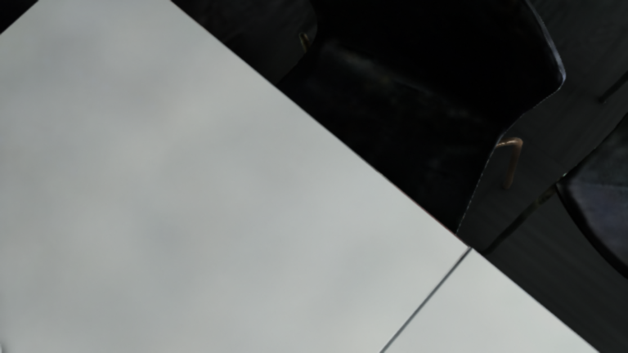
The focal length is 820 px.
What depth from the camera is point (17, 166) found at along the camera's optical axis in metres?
1.212

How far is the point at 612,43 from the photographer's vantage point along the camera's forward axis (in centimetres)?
205.4

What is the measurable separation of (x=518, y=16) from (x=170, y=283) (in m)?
0.638

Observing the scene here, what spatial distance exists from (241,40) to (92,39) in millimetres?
834

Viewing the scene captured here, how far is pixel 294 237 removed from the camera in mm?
1167

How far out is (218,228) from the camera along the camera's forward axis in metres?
1.174

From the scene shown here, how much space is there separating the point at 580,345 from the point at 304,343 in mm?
371

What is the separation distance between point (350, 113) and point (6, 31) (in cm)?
62.1

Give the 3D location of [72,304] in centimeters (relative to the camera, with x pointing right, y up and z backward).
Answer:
(-33.6, -17.8, -114.4)

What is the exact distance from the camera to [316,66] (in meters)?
1.544

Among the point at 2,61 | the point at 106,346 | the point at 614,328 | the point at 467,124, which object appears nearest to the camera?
the point at 106,346

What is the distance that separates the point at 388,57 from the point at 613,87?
0.662 metres

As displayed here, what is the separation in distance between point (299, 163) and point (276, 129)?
64mm

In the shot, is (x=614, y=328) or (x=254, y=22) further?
(x=254, y=22)

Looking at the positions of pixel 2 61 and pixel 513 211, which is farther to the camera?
pixel 513 211

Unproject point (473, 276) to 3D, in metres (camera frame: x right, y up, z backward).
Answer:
(0.222, -0.139, -1.142)

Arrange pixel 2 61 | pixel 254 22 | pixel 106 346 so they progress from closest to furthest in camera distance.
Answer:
pixel 106 346
pixel 2 61
pixel 254 22

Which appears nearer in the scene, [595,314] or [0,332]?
[0,332]

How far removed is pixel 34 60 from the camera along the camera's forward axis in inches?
49.92

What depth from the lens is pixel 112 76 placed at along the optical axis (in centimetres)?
125.5

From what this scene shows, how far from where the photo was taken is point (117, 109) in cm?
123.7

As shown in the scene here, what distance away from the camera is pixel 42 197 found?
3.924 ft

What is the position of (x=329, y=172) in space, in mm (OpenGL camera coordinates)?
(23, 5, -1196)
